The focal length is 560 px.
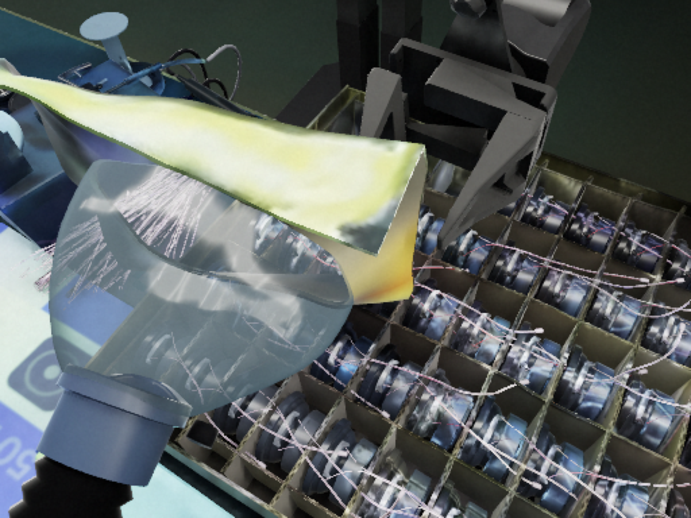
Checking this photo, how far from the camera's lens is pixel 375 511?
37.1 cm

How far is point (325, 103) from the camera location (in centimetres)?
146.4

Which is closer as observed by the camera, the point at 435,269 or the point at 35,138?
the point at 435,269

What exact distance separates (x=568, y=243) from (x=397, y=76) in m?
0.237

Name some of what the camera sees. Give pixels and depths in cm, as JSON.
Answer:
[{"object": "solder spool", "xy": [101, 26], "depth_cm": 65.3}, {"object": "hood", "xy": [162, 231], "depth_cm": 27.8}]

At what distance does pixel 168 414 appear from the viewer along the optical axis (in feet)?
0.961

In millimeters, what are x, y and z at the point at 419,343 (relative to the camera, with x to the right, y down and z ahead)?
(58, 66, 437)

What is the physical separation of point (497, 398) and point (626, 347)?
0.104 metres

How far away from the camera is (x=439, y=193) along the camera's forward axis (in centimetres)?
51.4

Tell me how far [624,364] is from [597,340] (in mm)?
26

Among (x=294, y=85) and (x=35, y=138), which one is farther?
(x=294, y=85)

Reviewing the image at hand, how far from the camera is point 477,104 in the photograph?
0.314 meters

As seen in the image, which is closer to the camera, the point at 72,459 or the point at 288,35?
the point at 72,459

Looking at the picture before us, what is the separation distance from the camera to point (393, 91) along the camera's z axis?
326mm

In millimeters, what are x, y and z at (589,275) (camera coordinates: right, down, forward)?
(214, 15, 490)

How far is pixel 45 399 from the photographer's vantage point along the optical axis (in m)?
0.476

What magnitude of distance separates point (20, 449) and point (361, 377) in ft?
0.929

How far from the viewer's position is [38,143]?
557 mm
